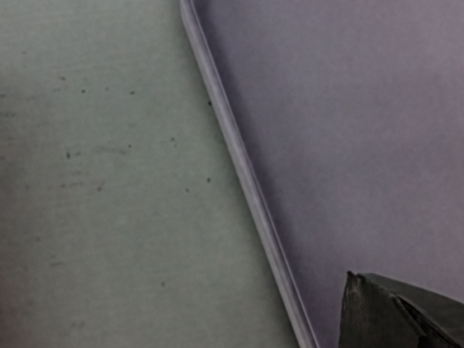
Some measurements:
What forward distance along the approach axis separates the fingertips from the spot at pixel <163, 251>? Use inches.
approx. 4.4 inches
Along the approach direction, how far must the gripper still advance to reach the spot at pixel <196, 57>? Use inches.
approx. 5.9 inches
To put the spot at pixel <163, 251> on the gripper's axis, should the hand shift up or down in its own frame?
down
